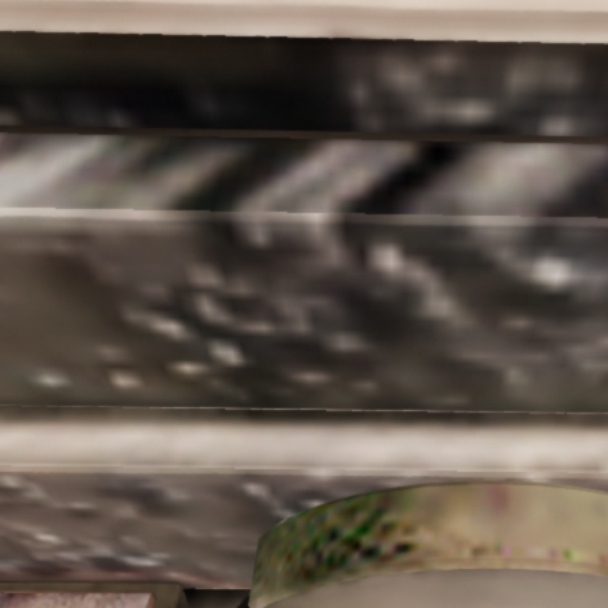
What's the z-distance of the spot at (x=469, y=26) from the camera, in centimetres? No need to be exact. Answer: Roughly 8 centimetres.
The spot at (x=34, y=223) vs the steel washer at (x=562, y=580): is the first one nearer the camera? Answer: Nope.
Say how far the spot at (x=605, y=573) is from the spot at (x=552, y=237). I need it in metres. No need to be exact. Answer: Roughly 0.04 metres.
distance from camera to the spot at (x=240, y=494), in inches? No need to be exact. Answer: Roughly 5 inches.
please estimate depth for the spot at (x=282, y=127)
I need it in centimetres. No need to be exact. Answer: Roughly 10 centimetres.
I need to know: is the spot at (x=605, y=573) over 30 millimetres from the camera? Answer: Yep.
